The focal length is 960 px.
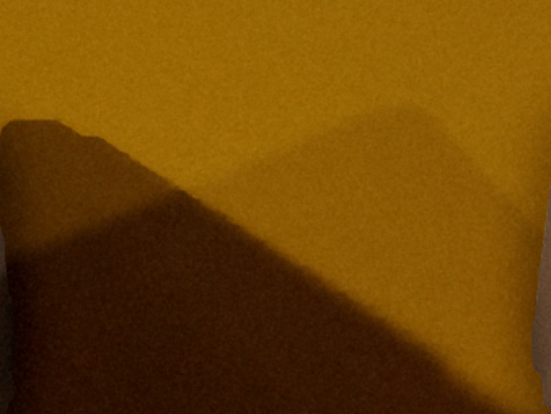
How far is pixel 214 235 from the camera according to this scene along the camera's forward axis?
76 mm

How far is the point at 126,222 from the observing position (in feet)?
0.25

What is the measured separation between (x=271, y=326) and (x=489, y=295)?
0.02 metres

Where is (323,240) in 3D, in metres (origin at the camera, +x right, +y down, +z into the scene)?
(0.004, 0.003, 0.077)

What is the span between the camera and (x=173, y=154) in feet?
0.25

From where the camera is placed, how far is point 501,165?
8.1cm

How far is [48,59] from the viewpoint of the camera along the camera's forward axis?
0.256 ft

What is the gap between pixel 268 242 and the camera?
0.250 ft

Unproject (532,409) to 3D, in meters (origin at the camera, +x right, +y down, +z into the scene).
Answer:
(0.020, 0.016, 0.075)

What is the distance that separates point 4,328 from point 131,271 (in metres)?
0.01

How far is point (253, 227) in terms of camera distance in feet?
0.25

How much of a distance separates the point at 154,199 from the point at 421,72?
2.5 centimetres

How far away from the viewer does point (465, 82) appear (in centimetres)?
8.3

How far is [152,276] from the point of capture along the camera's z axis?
75 millimetres

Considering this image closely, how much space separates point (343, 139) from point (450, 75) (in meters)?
0.01

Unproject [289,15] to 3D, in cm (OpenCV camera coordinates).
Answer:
(0.1, -1.6, 8.2)
